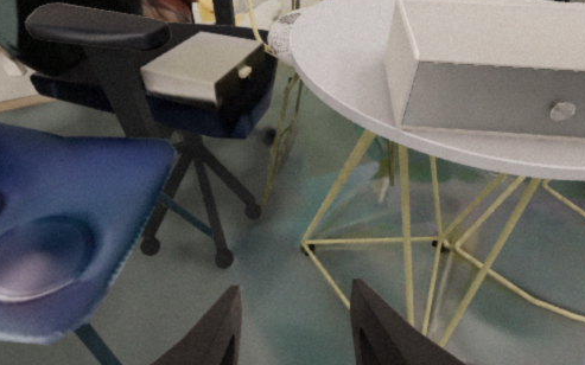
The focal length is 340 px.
- How far from the grey box at pixel 205,71 is the spot at 40,301? Reply in plain English.
- I'd say 51 cm.
- how far the spot at 211,74 from the spot at 198,97
Reply in plain English.
- Estimated: 6 cm.
- Please verify whether the lens is less than 60 cm from the wire chair at pixel 271,162.
- no
- So how far away from us is the grey box at pixel 205,71 in this picture? Reply in plain English.
- Around 74 cm.
- Say which is nearer to the lens: the spot at 226,77 or the spot at 40,301. Reply in plain English.
- The nearer one is the spot at 40,301.
- Would you say the spot at 198,97 lies more than 200 cm from where the camera is?
- no
